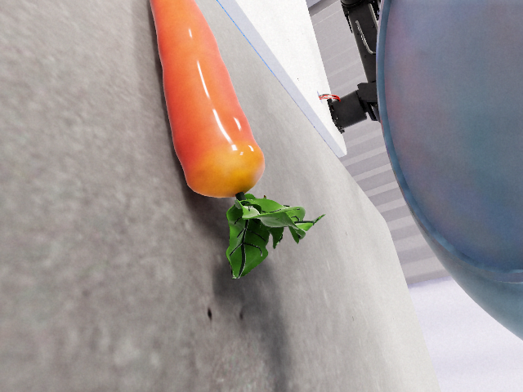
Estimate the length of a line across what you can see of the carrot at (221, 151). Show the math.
Physical size ≈ 11.2 cm
Edges: (157, 43), (277, 244)
Apparent size = sqrt((277 - 157)^2 + (244 - 43)^2) = 234 px
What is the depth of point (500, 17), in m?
0.085
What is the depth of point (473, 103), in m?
0.102
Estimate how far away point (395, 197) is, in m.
1.601
